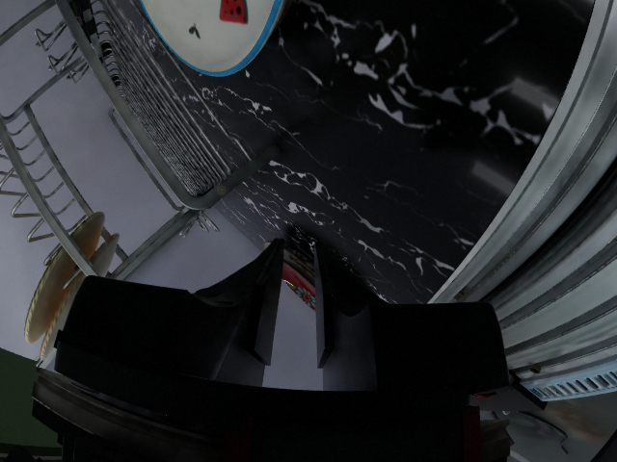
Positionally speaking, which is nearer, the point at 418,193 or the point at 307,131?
the point at 418,193

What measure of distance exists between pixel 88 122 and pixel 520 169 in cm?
73.8

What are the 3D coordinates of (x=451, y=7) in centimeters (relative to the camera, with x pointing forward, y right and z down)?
(6.5, 5.1, -8.0)

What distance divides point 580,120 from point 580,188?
34 mm

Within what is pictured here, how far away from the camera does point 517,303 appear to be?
0.459ft

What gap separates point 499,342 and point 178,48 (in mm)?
242

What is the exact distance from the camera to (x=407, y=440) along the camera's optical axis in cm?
2.4

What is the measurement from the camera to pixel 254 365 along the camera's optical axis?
0.093 metres

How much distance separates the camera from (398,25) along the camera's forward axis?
0.086 metres

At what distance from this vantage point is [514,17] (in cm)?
5.2

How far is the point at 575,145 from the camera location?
0.075 meters

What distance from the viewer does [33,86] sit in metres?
0.300

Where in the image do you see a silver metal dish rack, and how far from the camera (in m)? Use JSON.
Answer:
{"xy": [200, 205], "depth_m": 0.203}

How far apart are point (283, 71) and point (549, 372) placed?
31.1 centimetres

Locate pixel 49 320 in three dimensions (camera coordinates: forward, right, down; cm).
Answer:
(18.3, -26.8, 9.3)

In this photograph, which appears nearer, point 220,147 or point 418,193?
point 418,193

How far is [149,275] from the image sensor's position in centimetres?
75.1

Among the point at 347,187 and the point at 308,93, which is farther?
the point at 347,187
